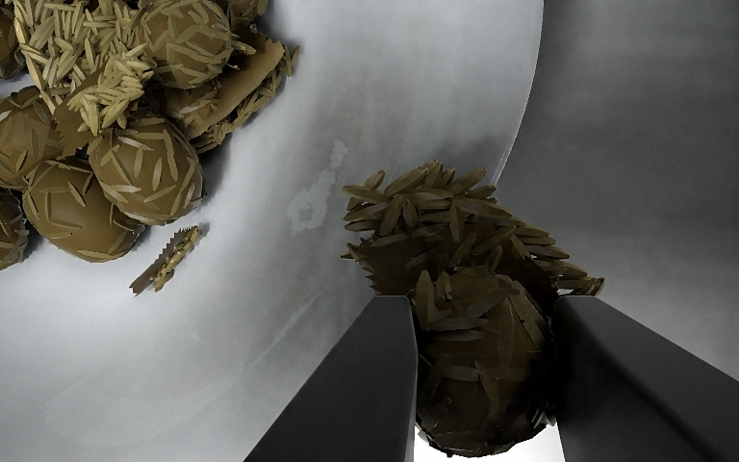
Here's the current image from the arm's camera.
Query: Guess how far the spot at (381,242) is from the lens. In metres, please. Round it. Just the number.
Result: 0.08
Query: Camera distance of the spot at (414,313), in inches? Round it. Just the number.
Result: 3
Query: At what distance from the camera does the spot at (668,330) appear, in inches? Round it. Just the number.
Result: 6
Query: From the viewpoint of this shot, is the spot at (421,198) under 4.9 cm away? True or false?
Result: False
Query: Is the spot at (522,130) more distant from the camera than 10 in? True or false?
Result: False
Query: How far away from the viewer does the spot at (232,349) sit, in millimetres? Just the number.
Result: 132
